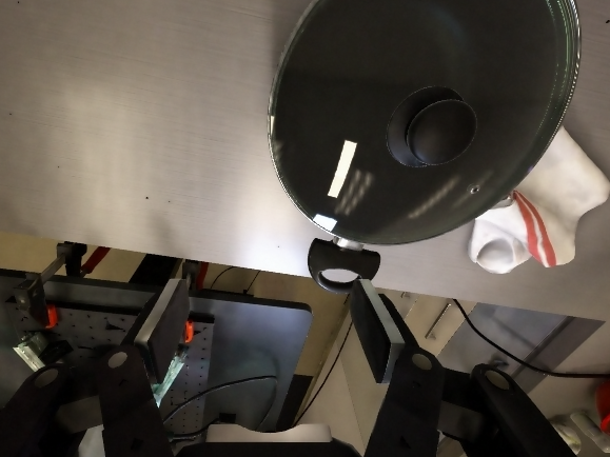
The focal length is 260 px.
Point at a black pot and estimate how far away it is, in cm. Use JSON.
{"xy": [323, 254], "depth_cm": 28.5}
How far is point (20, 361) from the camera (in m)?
0.46
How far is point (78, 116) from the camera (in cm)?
32.0
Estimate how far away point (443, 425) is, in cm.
7.9
